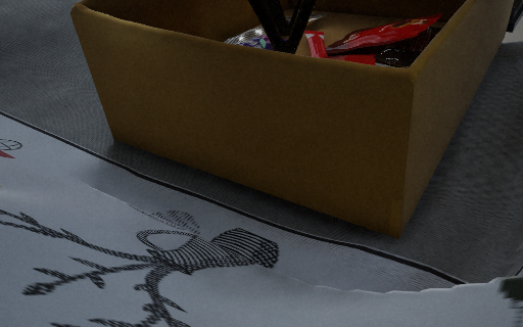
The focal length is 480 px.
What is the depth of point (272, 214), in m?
0.35
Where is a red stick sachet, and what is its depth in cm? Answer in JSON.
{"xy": [314, 38], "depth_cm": 49.9}
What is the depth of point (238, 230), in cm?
32.6
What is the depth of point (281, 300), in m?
0.22
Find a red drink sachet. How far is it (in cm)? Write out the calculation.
Location: (393, 32)
Edge pixels: (328, 46), (433, 24)
Span in pixels = sqrt((433 - 328)^2 + (46 - 24)^2) = 107 px
Actual span: about 10.7 cm
Distance = focal length * actual span / span in pixels = 480 * 10.7 / 107 = 48.0 cm
